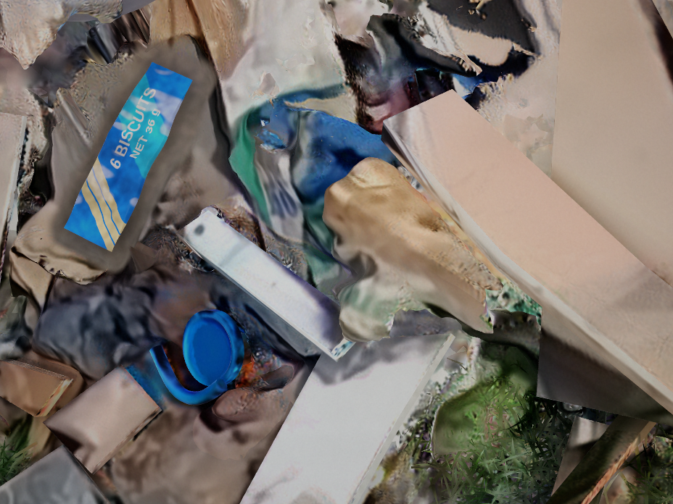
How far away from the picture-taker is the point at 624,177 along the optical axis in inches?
49.08

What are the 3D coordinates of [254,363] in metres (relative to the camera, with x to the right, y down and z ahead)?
(-0.065, 0.089, 1.346)

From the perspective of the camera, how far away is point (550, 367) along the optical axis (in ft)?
4.134

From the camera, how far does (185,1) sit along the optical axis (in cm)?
137.0

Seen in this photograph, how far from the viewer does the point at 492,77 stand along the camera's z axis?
4.535 ft

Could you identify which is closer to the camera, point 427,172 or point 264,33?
point 427,172

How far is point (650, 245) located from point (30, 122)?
531mm

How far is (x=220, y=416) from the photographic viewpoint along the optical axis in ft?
4.282

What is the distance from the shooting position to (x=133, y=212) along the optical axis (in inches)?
54.27

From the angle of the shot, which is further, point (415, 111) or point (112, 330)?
point (112, 330)

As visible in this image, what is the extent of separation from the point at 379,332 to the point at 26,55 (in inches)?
13.12

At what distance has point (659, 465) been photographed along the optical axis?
1.261 metres

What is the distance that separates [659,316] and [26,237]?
52.3 cm

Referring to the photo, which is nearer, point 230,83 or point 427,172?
point 427,172

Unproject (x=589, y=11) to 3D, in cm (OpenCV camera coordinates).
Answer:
(18.7, -17.8, 124.8)

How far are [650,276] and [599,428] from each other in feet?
0.438

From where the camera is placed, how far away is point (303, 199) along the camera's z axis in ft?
4.288
